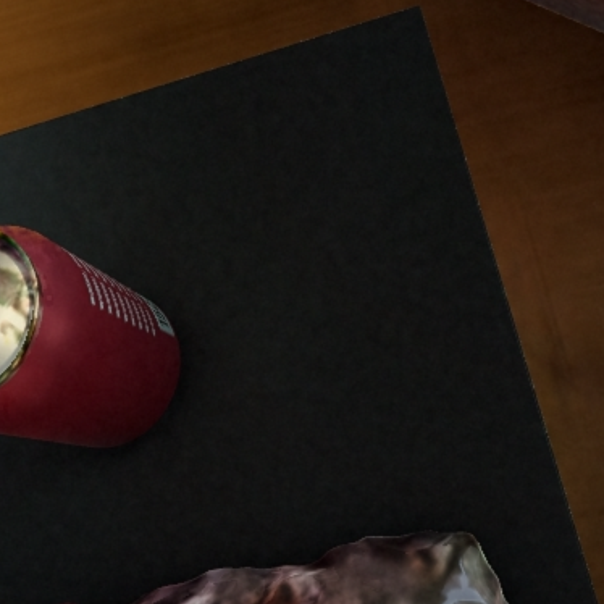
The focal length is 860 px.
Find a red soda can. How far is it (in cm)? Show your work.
Position in the image: (49, 315)
Opposite edges: (16, 435), (45, 237)
Size in the image = √((45 − 16)² + (435 − 237)²) = 200 px
Real size ≈ 6.7 cm
Depth = focal length × real size ÷ size in the image = 860 × 6.7 ÷ 200 = 28.8 cm
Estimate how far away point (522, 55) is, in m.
0.88
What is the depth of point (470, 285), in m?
0.36
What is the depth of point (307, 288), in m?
0.37
